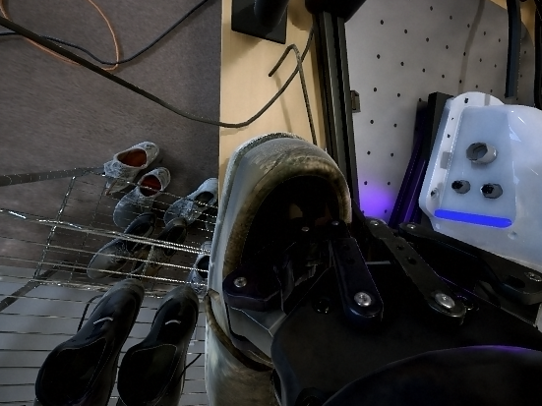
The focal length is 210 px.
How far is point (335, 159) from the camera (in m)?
0.234
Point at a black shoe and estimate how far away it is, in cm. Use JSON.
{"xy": [176, 318], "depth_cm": 34.6}
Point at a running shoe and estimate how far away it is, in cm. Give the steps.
Pixel: (138, 153)
Endpoints: (124, 150), (140, 170)
Size in pixels = √((140 − 124)² + (170 − 150)²) = 26 px
Physical size ≈ 9.5 cm
Depth = focal length × physical size ÷ size in pixels = 210 × 9.5 ÷ 26 = 76.7 cm
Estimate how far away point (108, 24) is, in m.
0.761
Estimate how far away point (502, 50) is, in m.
0.348
